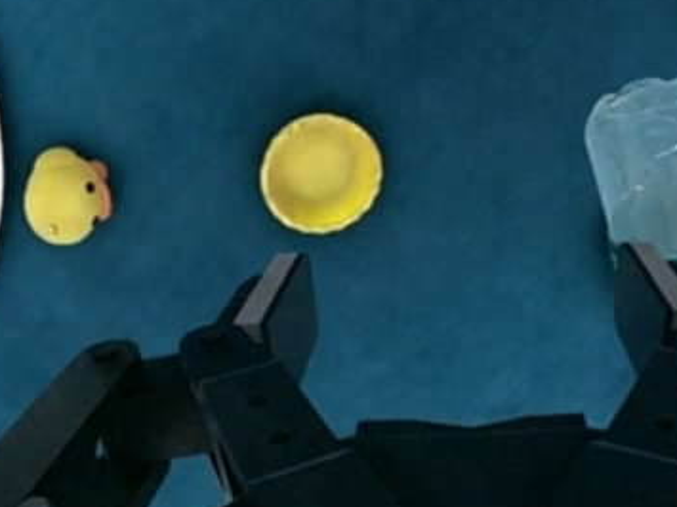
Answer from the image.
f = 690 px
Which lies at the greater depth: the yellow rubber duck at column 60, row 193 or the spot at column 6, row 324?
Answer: the spot at column 6, row 324
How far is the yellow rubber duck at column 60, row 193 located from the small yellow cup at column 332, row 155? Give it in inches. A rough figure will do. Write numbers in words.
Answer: four inches
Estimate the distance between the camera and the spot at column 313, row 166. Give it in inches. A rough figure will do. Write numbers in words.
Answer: eleven inches
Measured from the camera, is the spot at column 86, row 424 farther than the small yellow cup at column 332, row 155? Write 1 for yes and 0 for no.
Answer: 0
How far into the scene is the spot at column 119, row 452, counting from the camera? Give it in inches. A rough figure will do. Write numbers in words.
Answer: four inches
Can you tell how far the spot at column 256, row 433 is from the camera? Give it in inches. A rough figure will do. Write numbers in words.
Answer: three inches
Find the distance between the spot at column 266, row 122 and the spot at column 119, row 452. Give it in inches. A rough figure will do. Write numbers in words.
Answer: seven inches
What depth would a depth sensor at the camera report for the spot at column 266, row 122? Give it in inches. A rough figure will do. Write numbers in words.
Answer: eleven inches
